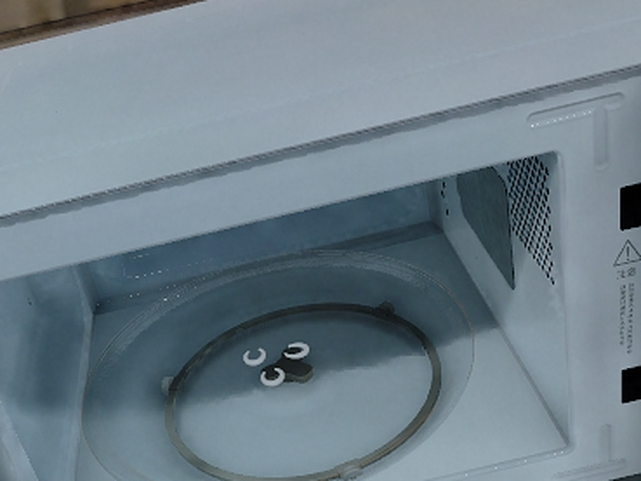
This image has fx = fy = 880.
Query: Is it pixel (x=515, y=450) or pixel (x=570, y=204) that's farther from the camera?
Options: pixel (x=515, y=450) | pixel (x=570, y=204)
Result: pixel (x=515, y=450)
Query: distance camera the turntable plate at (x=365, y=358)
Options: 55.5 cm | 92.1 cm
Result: 55.5 cm
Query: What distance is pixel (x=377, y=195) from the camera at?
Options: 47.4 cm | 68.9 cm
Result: 68.9 cm
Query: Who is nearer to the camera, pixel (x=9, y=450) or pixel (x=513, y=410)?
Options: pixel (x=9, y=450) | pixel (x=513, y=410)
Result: pixel (x=9, y=450)
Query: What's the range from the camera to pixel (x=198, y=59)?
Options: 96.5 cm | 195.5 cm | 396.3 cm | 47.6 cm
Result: 47.6 cm
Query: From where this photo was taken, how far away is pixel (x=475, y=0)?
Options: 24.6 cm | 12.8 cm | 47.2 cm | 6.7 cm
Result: 47.2 cm
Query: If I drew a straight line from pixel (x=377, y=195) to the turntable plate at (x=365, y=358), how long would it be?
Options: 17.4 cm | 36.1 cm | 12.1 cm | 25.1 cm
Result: 17.4 cm
